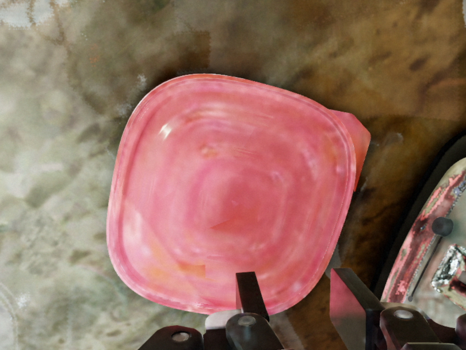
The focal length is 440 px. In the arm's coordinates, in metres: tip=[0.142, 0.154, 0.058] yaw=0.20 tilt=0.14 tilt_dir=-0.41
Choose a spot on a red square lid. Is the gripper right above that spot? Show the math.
Red square lid: at (175, 212)
Spot straight below the gripper: (228, 197)
Gap right in the picture ~ -0.034 m
Gap up in the picture ~ -0.007 m
Picture right, in the arm's axes = (cos(yaw), sin(yaw)) = (cos(0.20), sin(0.20)) = (0.980, 0.199)
Picture up, in the arm's axes = (-sin(yaw), cos(yaw)) = (-0.199, 0.980)
Move = gap right * picture right + gap up * picture up = -0.034 * (0.980, 0.199) + (-0.007) * (-0.199, 0.980) = (-0.032, -0.014) m
Target = tip + move = (0.142, 0.154) + (-0.032, -0.014) = (0.110, 0.140) m
Distance to move = sqrt((-0.032)**2 + (-0.014)**2) = 0.035 m
Lined up (within 0.02 m)? 0.035 >= 0.02, so no
